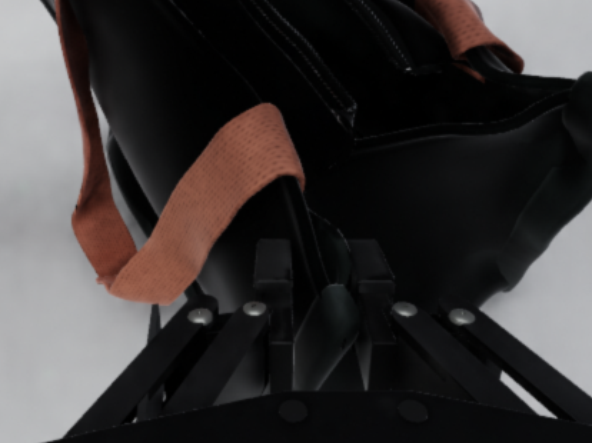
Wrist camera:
What's the distance from my viewpoint to the spot at pixel (150, 293), in inches?
Answer: ~7.8 inches
What's the distance from my viewpoint to the spot at pixel (406, 149), in inches?
Answer: ~5.7 inches
What's the distance from my viewpoint to the spot at pixel (39, 149), in inches?
Answer: ~13.0 inches
What's the distance from my viewpoint to the spot at pixel (321, 103), in inches?
Answer: ~5.2 inches
What's the distance from my viewpoint to the spot at pixel (188, 332), in inches?
Answer: ~3.3 inches
What's the distance from my viewpoint to the spot at pixel (82, 89), in inches?
Answer: ~7.9 inches
